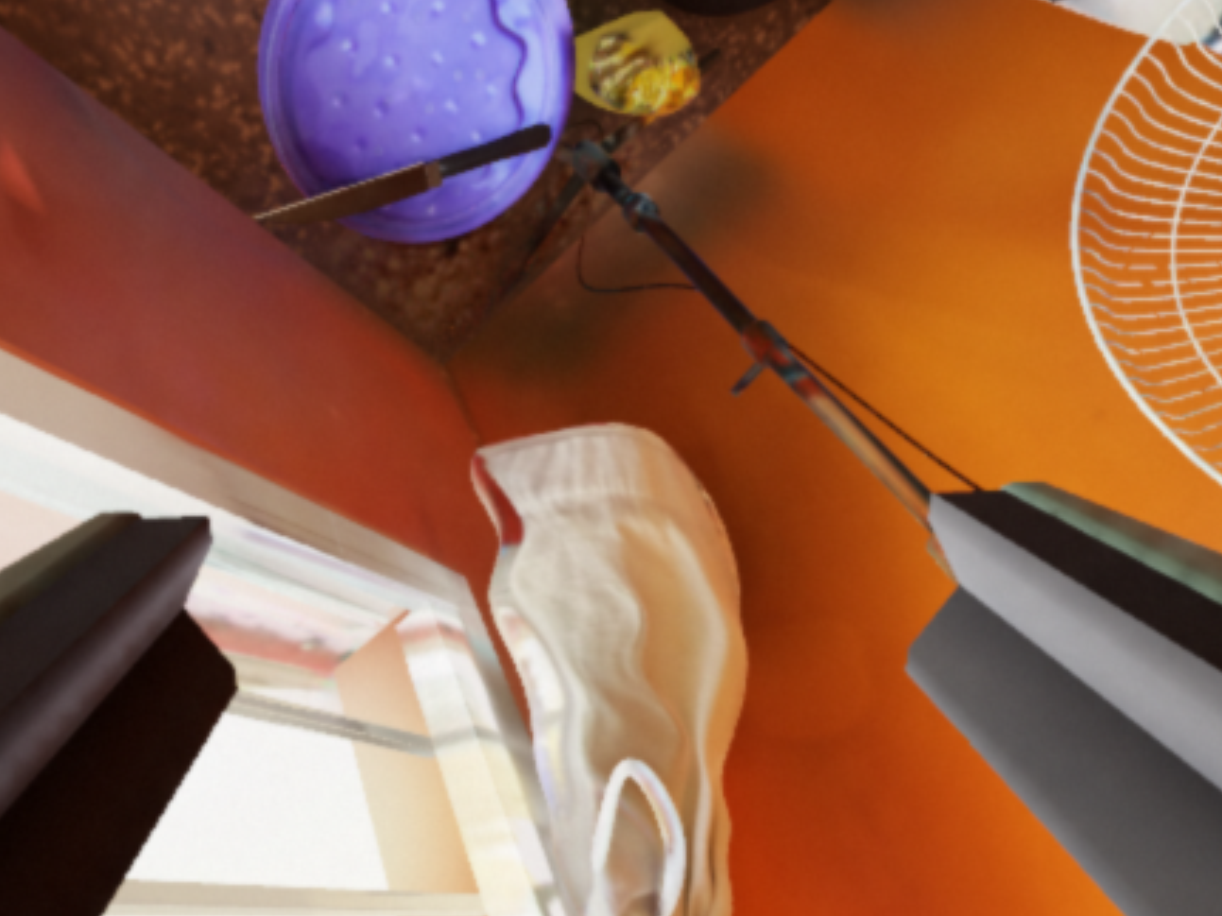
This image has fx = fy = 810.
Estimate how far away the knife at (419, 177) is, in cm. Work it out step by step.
Actual size ~ 21.6 cm
Edge pixels: (283, 223), (552, 134)
Size in pixels = sqrt((552 - 283)**2 + (223 - 134)**2) = 283 px
Distance = focal length * actual size / size in pixels = 810 * 21.6 / 283 = 61.8 cm
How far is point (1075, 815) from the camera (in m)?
0.065
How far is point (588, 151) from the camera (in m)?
0.774
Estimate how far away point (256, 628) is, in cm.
58.5
